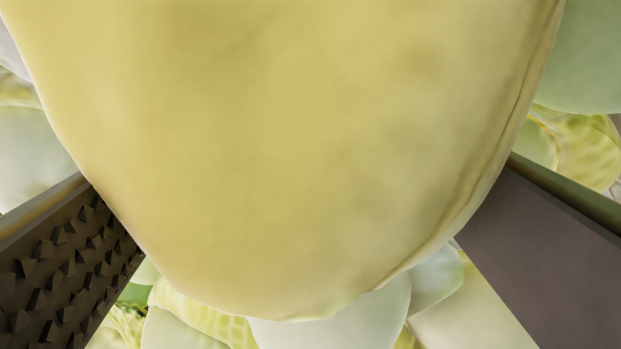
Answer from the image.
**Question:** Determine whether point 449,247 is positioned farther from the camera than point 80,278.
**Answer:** yes

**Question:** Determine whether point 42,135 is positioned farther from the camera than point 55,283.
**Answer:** yes

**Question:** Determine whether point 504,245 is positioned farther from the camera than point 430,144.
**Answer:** yes

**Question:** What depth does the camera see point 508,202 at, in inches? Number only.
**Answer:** 2.6

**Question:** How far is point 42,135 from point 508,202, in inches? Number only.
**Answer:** 9.4

